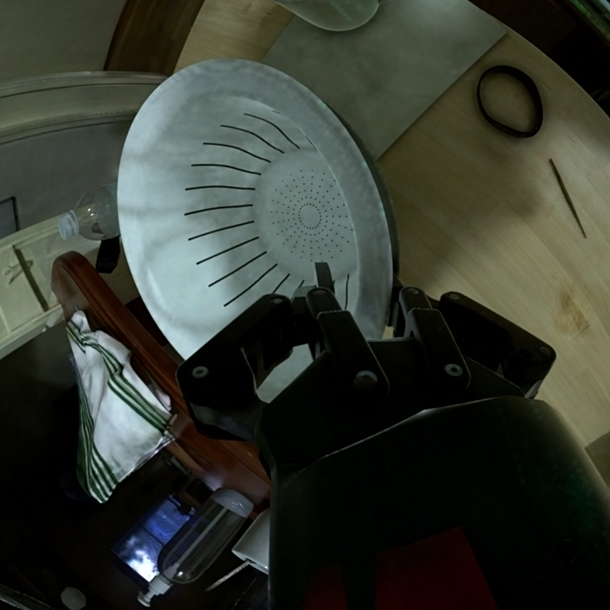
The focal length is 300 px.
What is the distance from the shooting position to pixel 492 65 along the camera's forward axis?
164mm

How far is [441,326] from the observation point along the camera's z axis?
9.3cm

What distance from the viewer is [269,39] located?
0.236 metres

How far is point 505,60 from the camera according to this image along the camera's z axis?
0.508 ft

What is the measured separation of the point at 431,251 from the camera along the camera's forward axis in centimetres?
27.7

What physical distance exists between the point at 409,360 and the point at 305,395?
0.115 ft

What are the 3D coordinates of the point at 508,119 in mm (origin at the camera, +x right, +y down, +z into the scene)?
(181, -163, 183)

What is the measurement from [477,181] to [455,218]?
0.042 meters

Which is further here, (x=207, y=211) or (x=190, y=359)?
(x=207, y=211)

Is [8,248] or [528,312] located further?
[8,248]

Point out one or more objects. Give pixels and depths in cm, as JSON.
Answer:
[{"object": "green striped towel", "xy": [110, 446], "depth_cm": 29.7}, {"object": "black band", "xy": [537, 102], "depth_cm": 15.2}, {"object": "clear pump bottle", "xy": [210, 541], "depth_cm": 33.6}, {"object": "white colander", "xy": [296, 190], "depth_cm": 30.3}]

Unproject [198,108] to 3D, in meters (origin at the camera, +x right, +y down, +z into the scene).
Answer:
(-0.075, -0.139, 0.168)

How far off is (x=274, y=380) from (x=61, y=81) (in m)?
1.629

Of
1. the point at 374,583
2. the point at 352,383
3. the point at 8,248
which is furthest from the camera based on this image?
the point at 8,248

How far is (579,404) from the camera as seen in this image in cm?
24.8

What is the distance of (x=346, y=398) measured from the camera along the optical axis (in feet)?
0.238

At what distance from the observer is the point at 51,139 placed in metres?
0.938

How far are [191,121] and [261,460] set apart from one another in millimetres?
232
